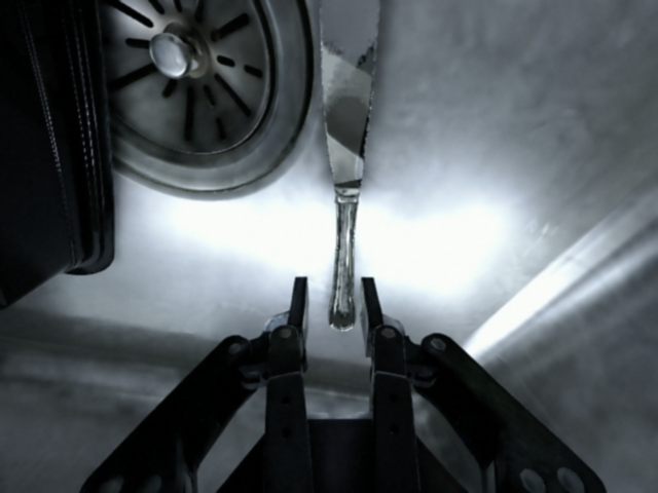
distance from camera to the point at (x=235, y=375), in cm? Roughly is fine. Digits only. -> 12
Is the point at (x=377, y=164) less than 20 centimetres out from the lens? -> yep
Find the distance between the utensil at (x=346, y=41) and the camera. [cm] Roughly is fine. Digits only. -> 9
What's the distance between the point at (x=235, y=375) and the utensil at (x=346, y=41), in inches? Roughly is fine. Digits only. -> 6
